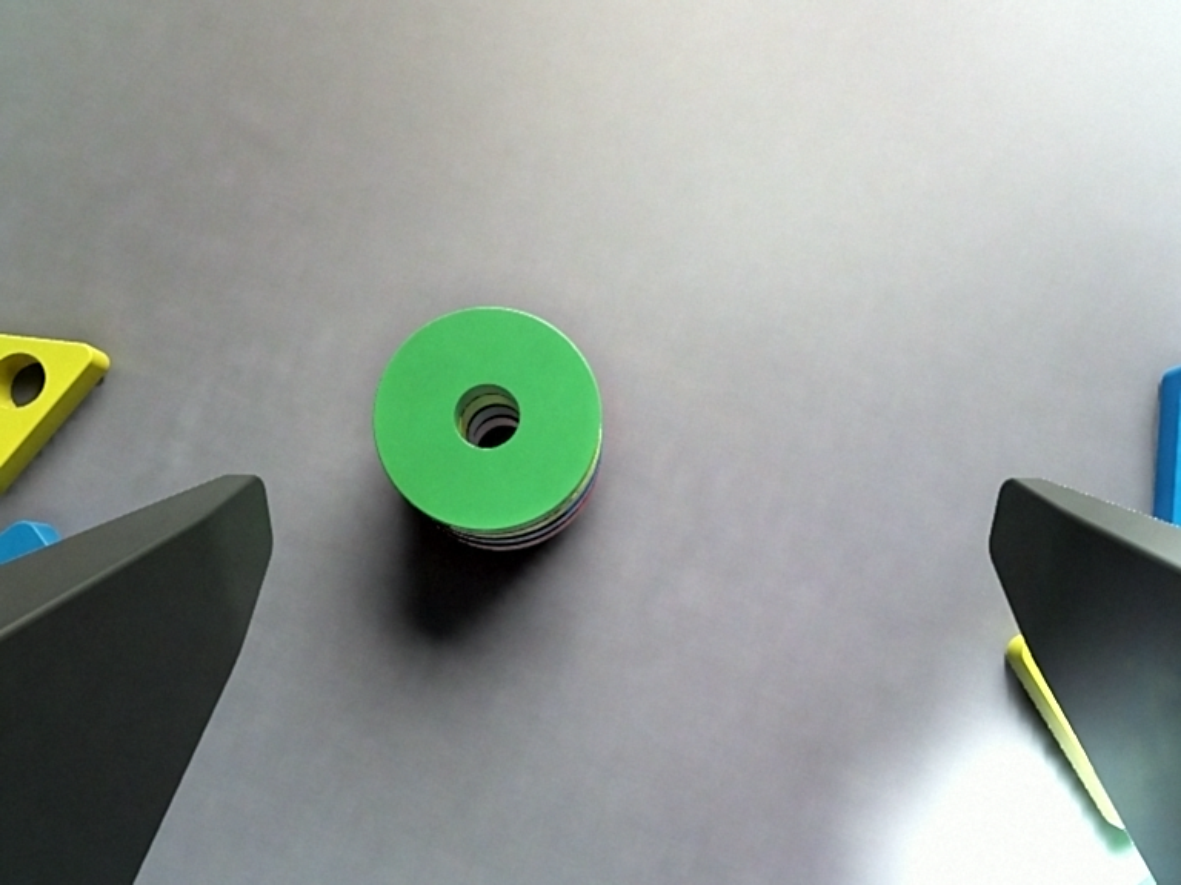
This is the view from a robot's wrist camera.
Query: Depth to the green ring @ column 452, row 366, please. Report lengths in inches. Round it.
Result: 7 inches
